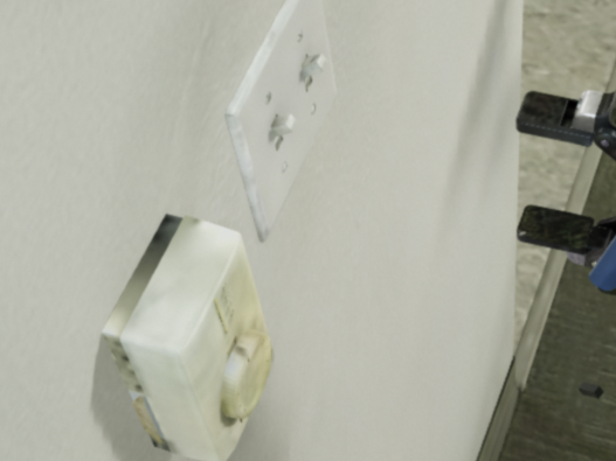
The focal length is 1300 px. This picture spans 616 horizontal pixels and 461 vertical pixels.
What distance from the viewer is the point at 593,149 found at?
2.21m

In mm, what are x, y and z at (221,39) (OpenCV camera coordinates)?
(-42, -93, 629)

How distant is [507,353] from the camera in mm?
1823

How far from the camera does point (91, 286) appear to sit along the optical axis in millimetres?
561

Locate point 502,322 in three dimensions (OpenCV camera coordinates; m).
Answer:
(0.253, 0.121, 1.703)

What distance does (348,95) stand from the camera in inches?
32.96

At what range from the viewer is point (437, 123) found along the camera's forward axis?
42.85 inches

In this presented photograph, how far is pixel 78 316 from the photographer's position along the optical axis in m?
0.56

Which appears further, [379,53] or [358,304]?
[358,304]

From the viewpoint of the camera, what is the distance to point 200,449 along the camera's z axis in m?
0.65

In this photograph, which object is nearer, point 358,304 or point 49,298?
point 49,298

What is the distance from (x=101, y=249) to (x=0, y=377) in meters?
0.08

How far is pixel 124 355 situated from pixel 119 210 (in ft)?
0.23

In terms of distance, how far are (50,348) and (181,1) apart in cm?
16.4

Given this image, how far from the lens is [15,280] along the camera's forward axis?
500mm

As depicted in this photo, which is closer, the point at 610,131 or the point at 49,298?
the point at 49,298
